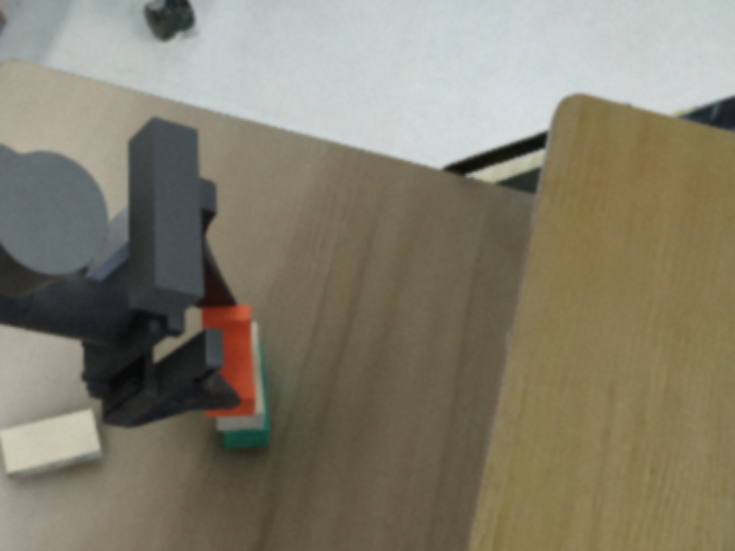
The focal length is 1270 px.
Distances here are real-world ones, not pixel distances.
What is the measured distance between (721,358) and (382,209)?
0.878ft

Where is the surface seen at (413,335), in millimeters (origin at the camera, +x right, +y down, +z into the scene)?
(30, 40, 877)

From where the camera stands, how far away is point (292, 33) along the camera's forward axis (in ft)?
5.99

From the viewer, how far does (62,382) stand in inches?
32.69

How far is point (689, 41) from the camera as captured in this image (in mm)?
1901

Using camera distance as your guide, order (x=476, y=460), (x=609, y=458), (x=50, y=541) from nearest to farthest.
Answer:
1. (x=609, y=458)
2. (x=50, y=541)
3. (x=476, y=460)

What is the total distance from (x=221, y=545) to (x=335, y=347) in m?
0.15

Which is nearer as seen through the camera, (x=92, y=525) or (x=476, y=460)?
(x=92, y=525)

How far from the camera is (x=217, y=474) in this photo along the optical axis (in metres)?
0.82

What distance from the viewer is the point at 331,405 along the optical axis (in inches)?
33.37

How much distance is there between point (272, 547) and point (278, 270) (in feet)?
0.63

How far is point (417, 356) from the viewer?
2.856 feet

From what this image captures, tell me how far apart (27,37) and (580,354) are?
1.25 m

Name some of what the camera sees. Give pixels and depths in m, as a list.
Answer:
- wood rectangular block [76, 435]: 0.800 m

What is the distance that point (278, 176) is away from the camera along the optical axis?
91.9 centimetres

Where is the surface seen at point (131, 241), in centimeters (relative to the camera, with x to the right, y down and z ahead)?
(-11.0, -1.6, 58.9)

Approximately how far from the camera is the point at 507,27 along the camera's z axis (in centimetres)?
187.4

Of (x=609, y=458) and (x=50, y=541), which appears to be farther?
(x=50, y=541)
